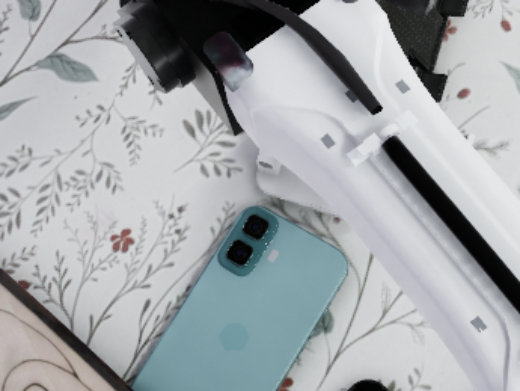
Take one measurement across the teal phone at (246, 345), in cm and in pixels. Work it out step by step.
Real size ≈ 7.2 cm
Edge pixels: (180, 305), (289, 371)
Apparent size = sqrt((289 - 180)^2 + (371 - 305)^2) = 127 px
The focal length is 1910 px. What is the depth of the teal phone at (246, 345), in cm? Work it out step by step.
Depth = focal length * real size / apparent size = 1910 * 7.2 / 127 = 108.3 cm
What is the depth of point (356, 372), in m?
1.064
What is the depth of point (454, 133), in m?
0.669
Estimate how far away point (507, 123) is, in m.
1.109
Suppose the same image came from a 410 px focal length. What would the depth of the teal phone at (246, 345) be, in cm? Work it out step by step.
Depth = focal length * real size / apparent size = 410 * 7.2 / 127 = 23.2 cm
